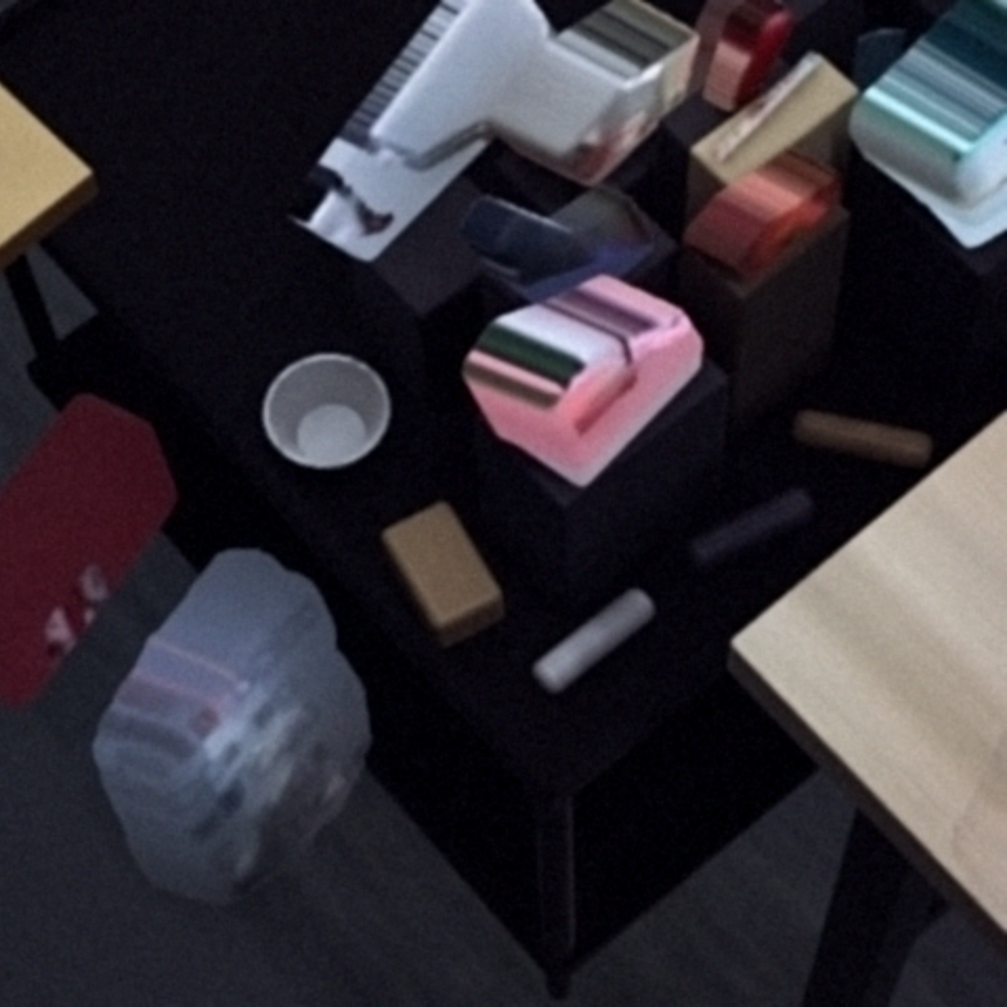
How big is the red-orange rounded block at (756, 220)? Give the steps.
Physical size ≈ 8.8 cm
Opposite edges: (713, 255), (826, 166)
Apparent size = √((826 - 713)² + (255 - 166)²) = 144 px
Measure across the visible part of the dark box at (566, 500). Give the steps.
Physical size ≈ 15.7 cm
Opposite edges: (484, 522), (721, 460)
Apparent size = √((721 - 484)² + (522 - 460)²) = 245 px
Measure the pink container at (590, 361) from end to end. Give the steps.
Physical size ≈ 11.9 cm
Opposite edges: (504, 438), (647, 295)
Apparent size = √((647 - 504)² + (438 - 295)²) = 202 px
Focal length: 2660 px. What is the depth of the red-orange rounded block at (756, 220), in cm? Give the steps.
Depth = focal length × physical size / apparent size = 2660 × 8.8 / 144 = 162.6 cm
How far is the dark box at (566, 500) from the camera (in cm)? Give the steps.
Depth = focal length × physical size / apparent size = 2660 × 15.7 / 245 = 170.5 cm
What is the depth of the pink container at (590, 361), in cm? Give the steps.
Depth = focal length × physical size / apparent size = 2660 × 11.9 / 202 = 156.7 cm
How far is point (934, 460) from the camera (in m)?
1.726
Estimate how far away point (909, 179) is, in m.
1.609
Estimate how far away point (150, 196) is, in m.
1.888
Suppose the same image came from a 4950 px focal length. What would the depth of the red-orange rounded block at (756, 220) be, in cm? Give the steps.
Depth = focal length × physical size / apparent size = 4950 × 8.8 / 144 = 302.5 cm
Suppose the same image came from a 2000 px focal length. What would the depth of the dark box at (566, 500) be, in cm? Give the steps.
Depth = focal length × physical size / apparent size = 2000 × 15.7 / 245 = 128.2 cm
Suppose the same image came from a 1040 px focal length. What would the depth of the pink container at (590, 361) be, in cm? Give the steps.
Depth = focal length × physical size / apparent size = 1040 × 11.9 / 202 = 61.3 cm
